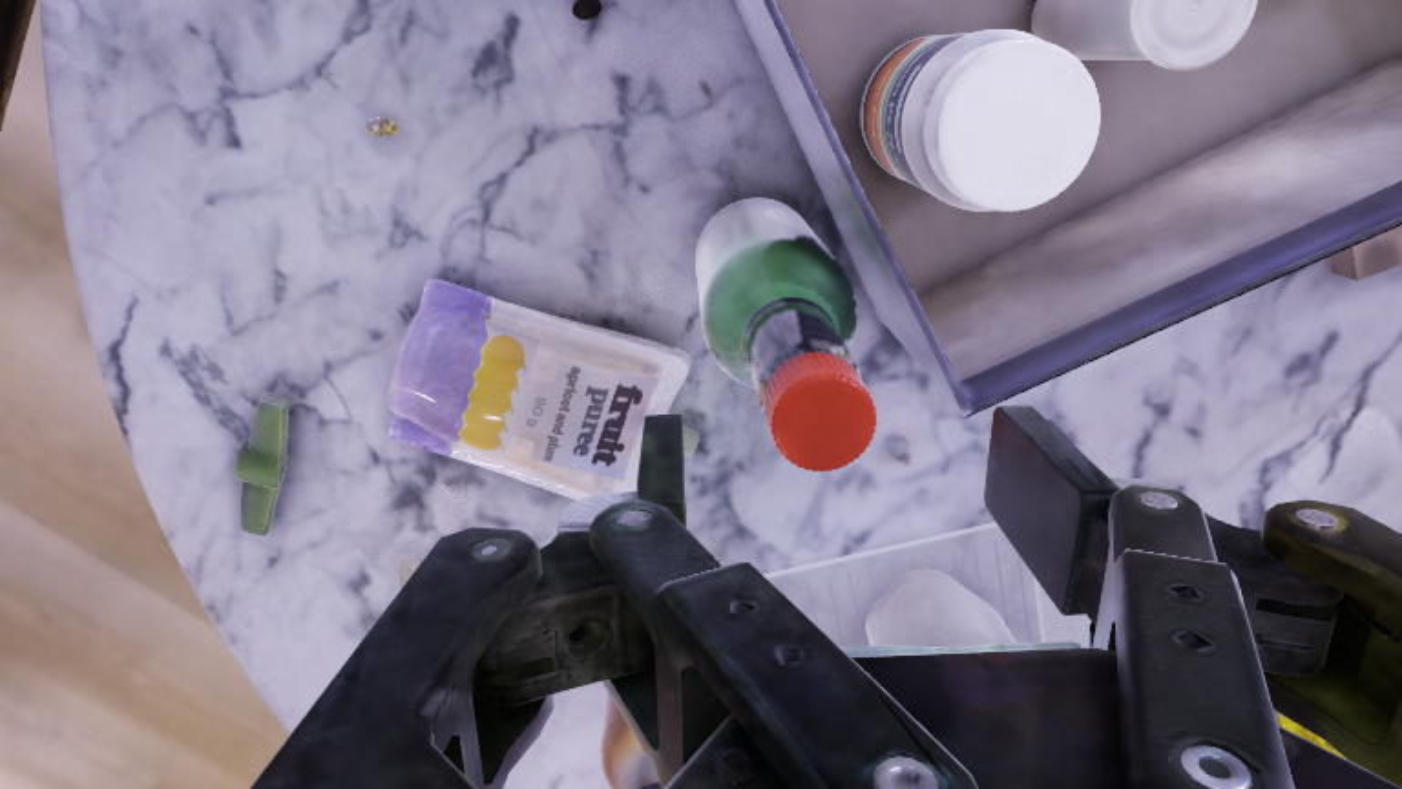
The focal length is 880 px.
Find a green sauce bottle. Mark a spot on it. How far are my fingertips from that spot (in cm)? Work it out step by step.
Where the fingertips would meet: at (830, 449), depth ≈ 17.1 cm
Green sauce bottle: at (753, 276), depth ≈ 25.5 cm
Forward = object depth - fingertip depth = 25.5 - 17.1 = 8.4 cm
Right of the fingertips ≈ -1.0 cm
Down from the fingertips ≈ -4.5 cm
Straight-line distance = sqrt(forward^2 + right^2 + down^2) = sqrt(8.4^2 + (-1.0)^2 + (-4.5)^2) = 9.6 cm
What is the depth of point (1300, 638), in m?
0.118
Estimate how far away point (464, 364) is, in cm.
34.2
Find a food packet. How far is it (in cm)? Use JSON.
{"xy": [462, 368], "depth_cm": 34.2}
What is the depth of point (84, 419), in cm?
116.2
